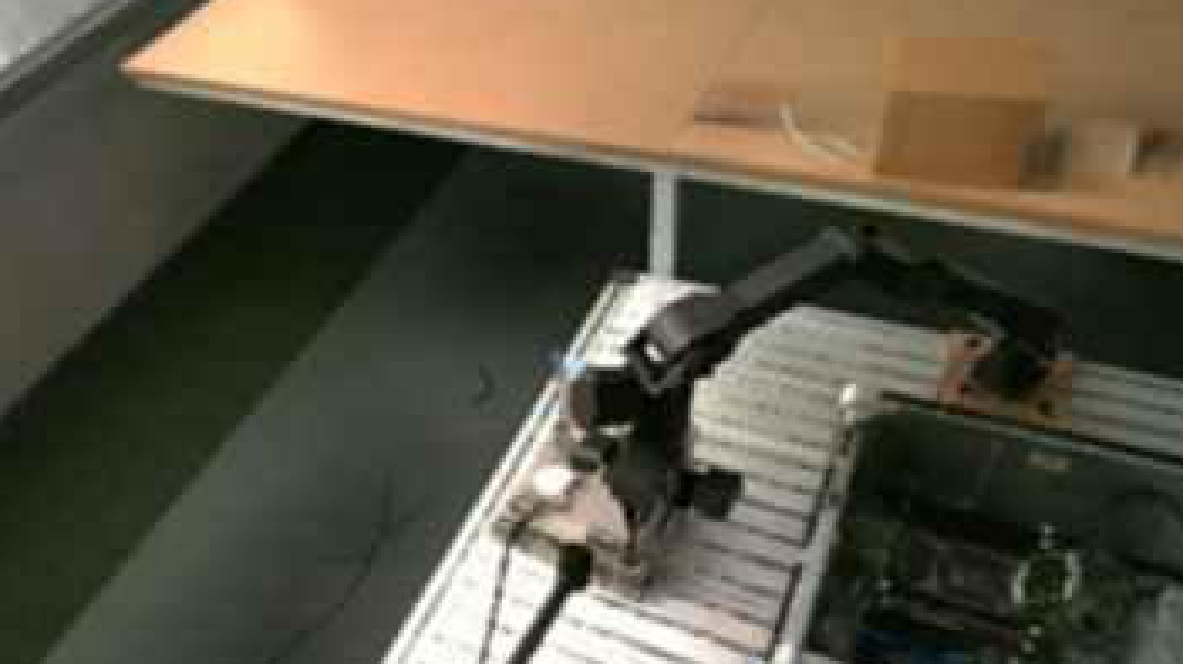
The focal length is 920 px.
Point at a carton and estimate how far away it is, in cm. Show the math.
Pixel: (979, 119)
Endpoints: (955, 181), (970, 40)
Apparent span = sqrt((970 - 955)^2 + (181 - 40)^2) = 142 px
Physical span ≈ 24.3 cm
Depth = focal length * physical span / apparent span = 920 * 24.3 / 142 = 157.4 cm
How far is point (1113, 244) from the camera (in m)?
1.550
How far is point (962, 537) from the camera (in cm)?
104.2
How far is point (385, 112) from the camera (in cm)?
208.6
